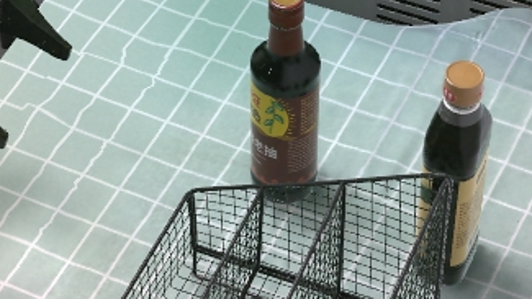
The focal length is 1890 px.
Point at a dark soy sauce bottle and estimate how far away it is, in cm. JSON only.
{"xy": [275, 100], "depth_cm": 165.7}
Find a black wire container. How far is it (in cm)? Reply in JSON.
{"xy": [259, 195], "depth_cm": 157.0}
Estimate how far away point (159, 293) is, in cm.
169.0
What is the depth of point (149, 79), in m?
1.878
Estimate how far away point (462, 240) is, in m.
1.645
